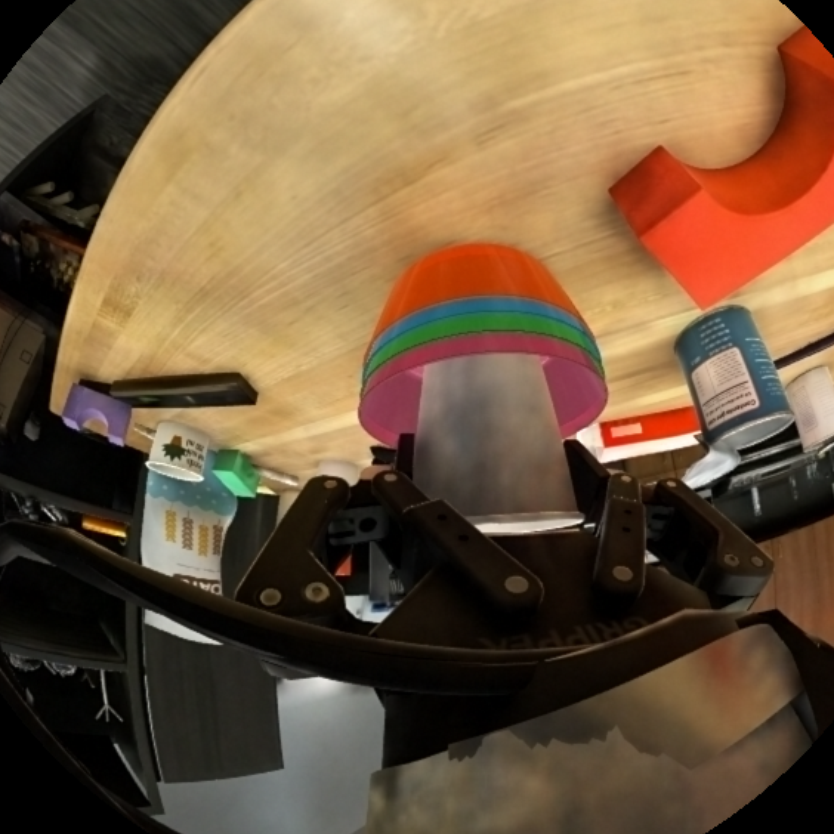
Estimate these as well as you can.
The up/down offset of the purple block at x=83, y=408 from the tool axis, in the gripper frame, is 1.6 cm down.
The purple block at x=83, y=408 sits 38.5 cm from the gripper's fingertips.
